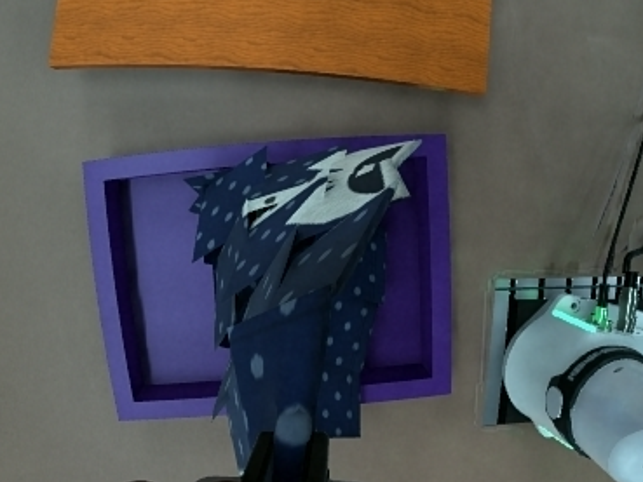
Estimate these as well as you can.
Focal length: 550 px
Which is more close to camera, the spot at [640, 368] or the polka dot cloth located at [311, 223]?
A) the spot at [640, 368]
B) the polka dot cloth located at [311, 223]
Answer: B) the polka dot cloth located at [311, 223]
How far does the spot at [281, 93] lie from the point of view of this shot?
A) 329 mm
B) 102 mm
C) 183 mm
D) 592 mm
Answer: D) 592 mm
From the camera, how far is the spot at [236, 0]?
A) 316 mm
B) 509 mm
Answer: B) 509 mm
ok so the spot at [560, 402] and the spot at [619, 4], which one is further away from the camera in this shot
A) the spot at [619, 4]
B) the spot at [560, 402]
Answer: A) the spot at [619, 4]
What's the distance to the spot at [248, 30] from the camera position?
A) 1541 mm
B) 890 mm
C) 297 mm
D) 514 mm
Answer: D) 514 mm
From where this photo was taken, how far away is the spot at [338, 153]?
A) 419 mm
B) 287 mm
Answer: A) 419 mm
